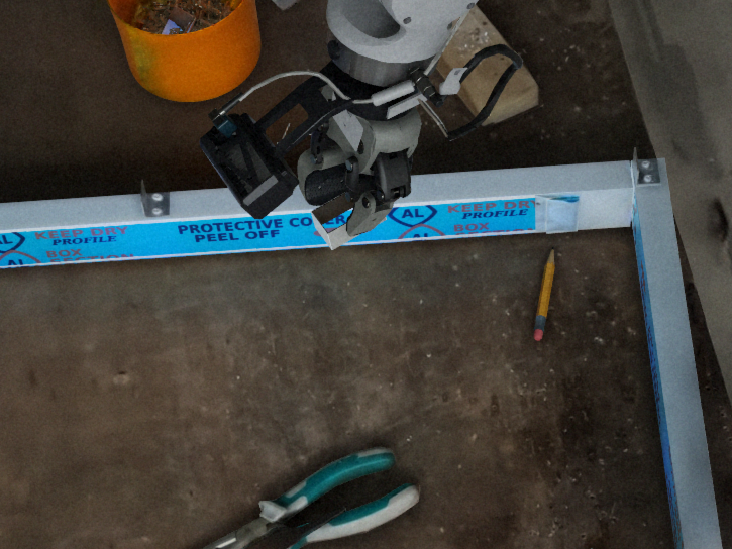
(1) Find the depth of the rectangular tube offcut at (327, 215).
Solution: 1.45 m
(2) depth from camera for the yellow pencil at (544, 297)
Solution: 1.51 m
(3) How much is the distance from the rectangular tube offcut at (327, 215) to the yellow pencil at (544, 297)?
Solution: 0.18 m
(4) Estimate depth: point (698, 523).
Solution: 1.35 m
(5) Find the distance between point (464, 197) and the camera.
Solution: 1.51 m
(6) What is the direct line distance between point (184, 93) and point (519, 110)?
Solution: 0.27 m
